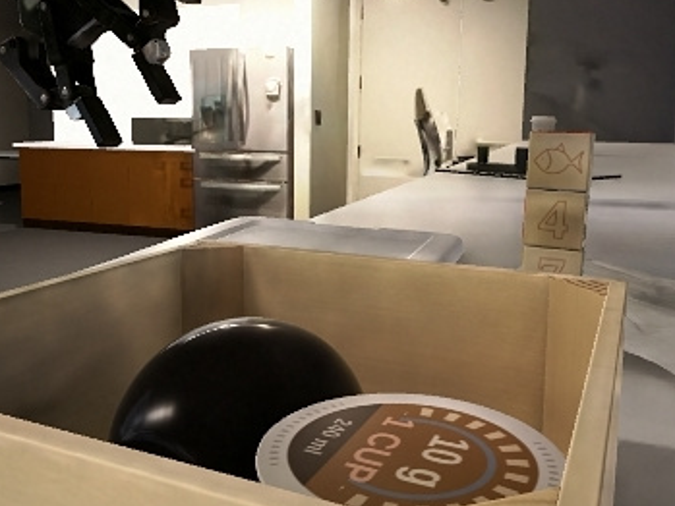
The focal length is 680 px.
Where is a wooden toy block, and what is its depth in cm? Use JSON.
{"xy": [550, 207], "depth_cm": 35.4}
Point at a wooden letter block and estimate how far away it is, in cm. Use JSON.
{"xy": [557, 165], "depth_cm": 35.0}
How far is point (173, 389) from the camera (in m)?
0.131
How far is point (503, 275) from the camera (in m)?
0.185
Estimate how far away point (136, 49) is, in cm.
44.0
